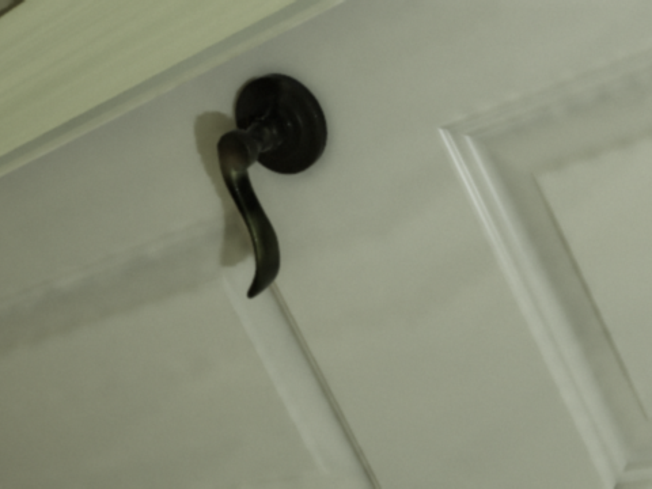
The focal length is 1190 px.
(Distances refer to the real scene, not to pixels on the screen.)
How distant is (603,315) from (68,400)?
0.50 metres

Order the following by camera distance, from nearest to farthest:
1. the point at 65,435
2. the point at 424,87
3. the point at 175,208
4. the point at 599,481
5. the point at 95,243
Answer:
the point at 424,87 < the point at 599,481 < the point at 175,208 < the point at 95,243 < the point at 65,435

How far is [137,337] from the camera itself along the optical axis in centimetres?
92.4

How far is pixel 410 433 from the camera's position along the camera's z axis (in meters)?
0.81

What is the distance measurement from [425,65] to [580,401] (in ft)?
0.74

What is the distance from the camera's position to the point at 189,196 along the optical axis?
0.83 m

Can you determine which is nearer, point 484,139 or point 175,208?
point 484,139

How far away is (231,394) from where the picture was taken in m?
0.89

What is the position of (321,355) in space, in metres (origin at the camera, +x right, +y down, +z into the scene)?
(-0.003, 0.077, 0.826)

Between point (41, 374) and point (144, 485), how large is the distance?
130 millimetres

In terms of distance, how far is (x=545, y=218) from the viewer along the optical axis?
690 millimetres

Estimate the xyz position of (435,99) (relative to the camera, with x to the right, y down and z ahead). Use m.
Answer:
(0.063, -0.084, 0.691)

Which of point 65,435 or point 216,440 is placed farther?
point 65,435

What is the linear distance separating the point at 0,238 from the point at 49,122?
33.8 cm

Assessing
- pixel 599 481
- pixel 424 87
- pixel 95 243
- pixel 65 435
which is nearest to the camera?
pixel 424 87

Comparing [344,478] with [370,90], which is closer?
[370,90]

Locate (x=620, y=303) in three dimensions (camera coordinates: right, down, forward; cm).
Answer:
(16.7, 3.4, 68.2)

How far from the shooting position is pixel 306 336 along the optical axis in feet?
2.71

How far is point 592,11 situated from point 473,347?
0.761 feet

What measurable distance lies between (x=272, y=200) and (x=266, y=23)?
252 mm

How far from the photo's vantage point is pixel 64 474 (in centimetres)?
105.7

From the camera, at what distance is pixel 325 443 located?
2.851 feet

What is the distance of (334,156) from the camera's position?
747 mm
